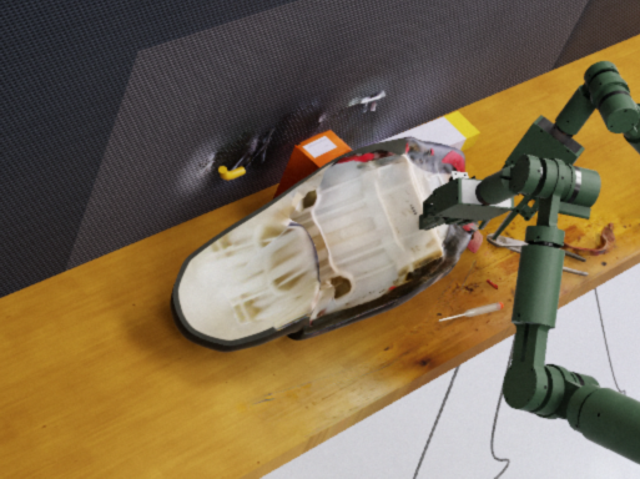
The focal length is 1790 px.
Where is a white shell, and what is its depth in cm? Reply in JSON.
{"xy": [351, 267], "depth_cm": 277.9}
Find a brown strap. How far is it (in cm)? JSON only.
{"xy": [608, 231], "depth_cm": 321.6}
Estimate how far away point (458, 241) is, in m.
2.943
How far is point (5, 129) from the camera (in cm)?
233.7
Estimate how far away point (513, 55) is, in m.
3.347
